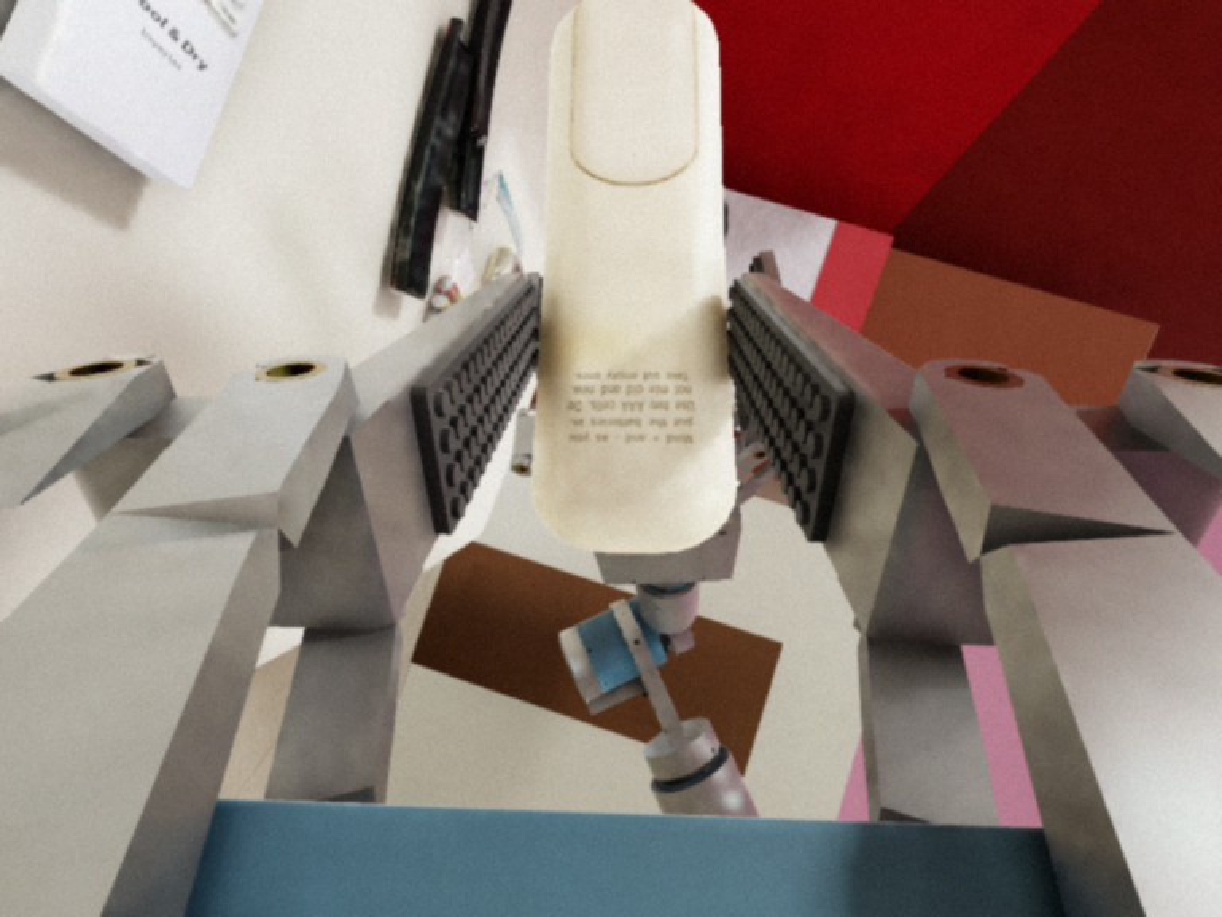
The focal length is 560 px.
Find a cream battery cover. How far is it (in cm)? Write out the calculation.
Pixel: (619, 53)
Edges: (572, 92), (695, 92)
Apparent size = 695 - 572 = 123 px
Physical size ≈ 2.9 cm
Depth = focal length * physical size / apparent size = 560 * 2.9 / 123 = 13.2 cm
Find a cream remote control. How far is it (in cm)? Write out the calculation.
Pixel: (649, 257)
Edges: (542, 278), (725, 278)
Apparent size = 725 - 542 = 183 px
Physical size ≈ 4.2 cm
Depth = focal length * physical size / apparent size = 560 * 4.2 / 183 = 12.9 cm
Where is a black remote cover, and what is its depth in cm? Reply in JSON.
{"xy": [417, 252], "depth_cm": 36.6}
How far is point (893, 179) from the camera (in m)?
1.018
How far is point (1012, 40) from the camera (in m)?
0.724
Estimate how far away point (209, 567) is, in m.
0.026
